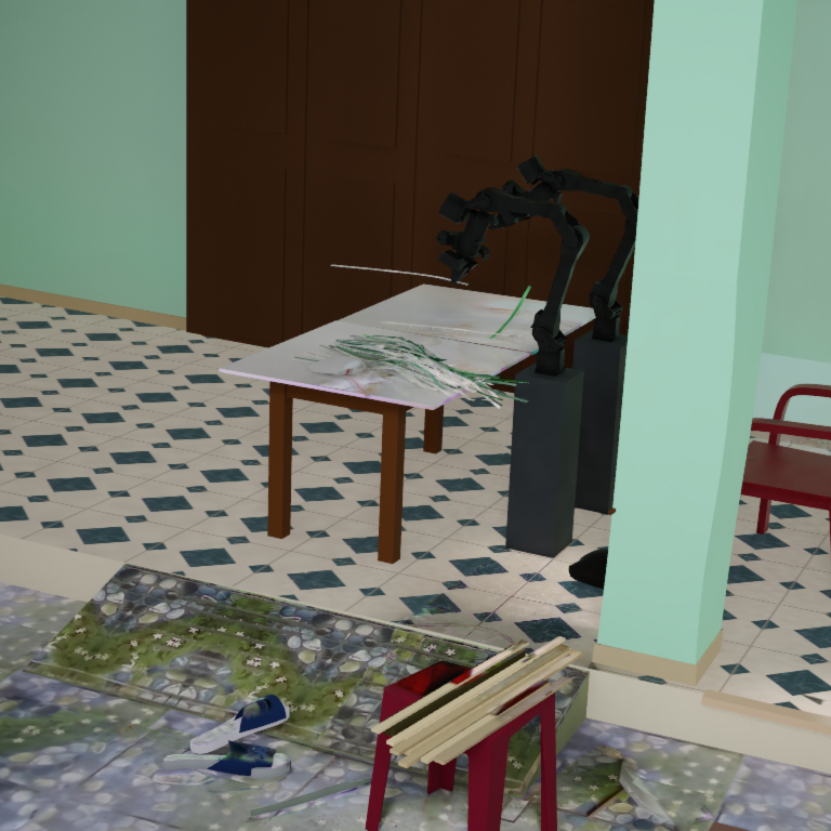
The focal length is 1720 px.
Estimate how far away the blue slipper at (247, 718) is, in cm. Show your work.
Physical span ≈ 21.8 cm
Endpoints: (190, 742), (284, 704)
Apparent span = √((284 - 190)² + (742 - 704)²) = 101 px
Distance from the camera = focal length · physical span / apparent span = 1720 · 21.8 / 101 = 371.2 cm
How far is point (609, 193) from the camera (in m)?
4.801
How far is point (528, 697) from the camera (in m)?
3.340
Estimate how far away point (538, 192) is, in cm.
487.0
